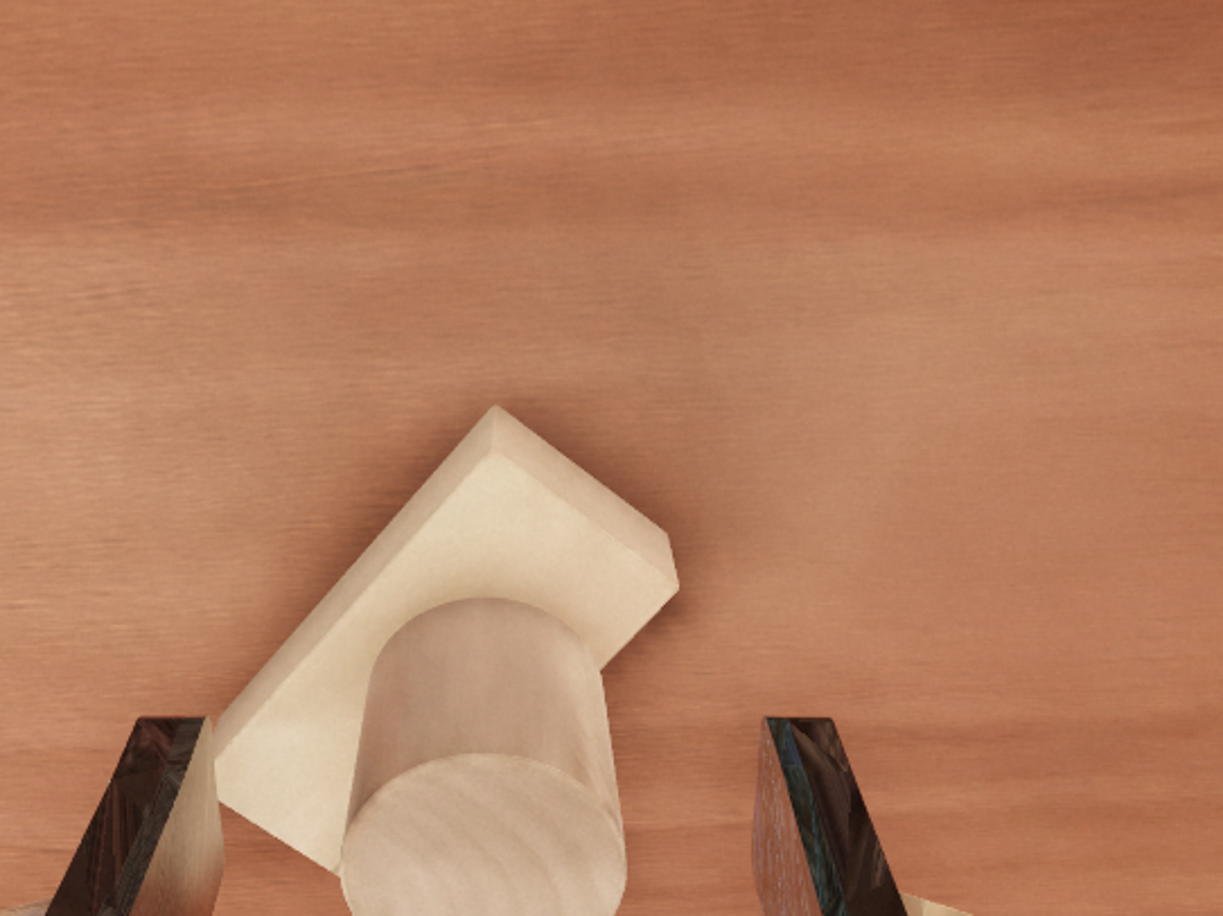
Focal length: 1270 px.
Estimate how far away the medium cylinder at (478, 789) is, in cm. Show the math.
True size ≈ 2.7 cm
Edge pixels: (352, 789), (617, 789)
Size in the image = 617 - 352 = 265 px
Distance = focal length * true size / size in the image = 1270 * 2.7 / 265 = 12.9 cm
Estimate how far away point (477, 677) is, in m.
0.134
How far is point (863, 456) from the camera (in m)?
0.160
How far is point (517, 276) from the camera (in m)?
0.152
